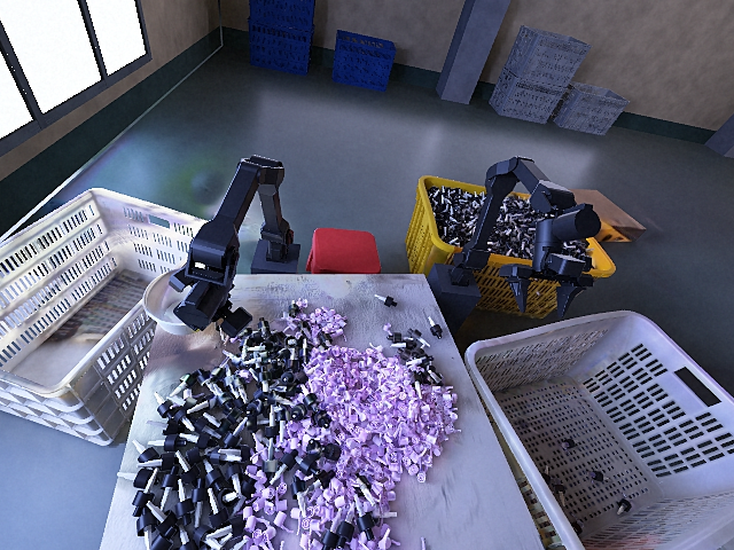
the white crate at 70,361 depth value ... 1.08 m
estimated depth of point 524,455 ... 0.82 m
line length point 524,455 to the white crate at 70,361 ... 1.40 m
point 57,183 depth ... 1.65 m
shallower of point 627,478 and point 168,185 ... Point 627,478
point 625,344 distance from lens ... 1.34 m
